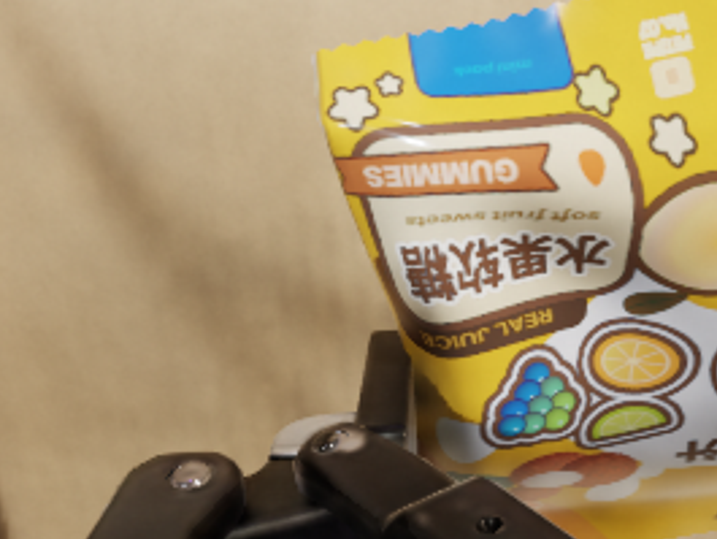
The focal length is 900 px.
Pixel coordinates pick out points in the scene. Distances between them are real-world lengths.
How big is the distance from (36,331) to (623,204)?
0.561 ft

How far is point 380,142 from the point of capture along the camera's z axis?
0.124 m

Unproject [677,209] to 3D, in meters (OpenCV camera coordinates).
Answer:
(0.045, -0.008, 0.122)

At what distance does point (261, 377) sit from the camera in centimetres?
24.3

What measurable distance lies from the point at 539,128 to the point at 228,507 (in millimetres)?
63

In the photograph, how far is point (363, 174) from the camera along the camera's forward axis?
127 millimetres

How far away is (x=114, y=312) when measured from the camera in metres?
0.238

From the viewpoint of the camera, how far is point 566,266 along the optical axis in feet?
0.432

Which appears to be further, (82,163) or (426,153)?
(82,163)

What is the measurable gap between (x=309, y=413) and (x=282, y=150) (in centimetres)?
7.3

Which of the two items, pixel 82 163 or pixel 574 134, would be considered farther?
pixel 82 163

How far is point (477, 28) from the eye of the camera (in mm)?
128

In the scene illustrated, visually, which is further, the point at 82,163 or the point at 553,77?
the point at 82,163

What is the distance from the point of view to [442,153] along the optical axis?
12.2 centimetres

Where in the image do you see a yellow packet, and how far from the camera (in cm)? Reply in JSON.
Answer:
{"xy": [531, 209], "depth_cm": 12.3}

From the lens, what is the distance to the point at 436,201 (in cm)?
12.5

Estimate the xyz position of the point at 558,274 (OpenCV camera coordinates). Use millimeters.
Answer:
(30, 1, 133)

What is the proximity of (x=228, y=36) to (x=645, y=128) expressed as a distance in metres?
0.115
